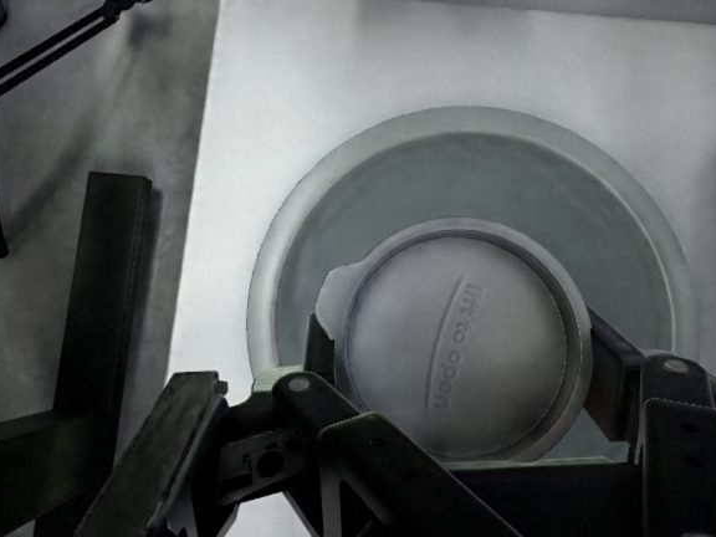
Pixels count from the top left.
direct distance the surface at (208, 292)–the surface at (550, 397) ... 12.8 cm.
more remote of the surface at (208, 292) and the surface at (550, 397) ... The surface at (208, 292).
distant one of the surface at (129, 448), the surface at (62, 390) ... The surface at (62, 390).
depth order the surface at (400, 326) vs the surface at (471, 530) - farther ... The surface at (400, 326).
depth to the surface at (538, 521) ... 8.5 cm.
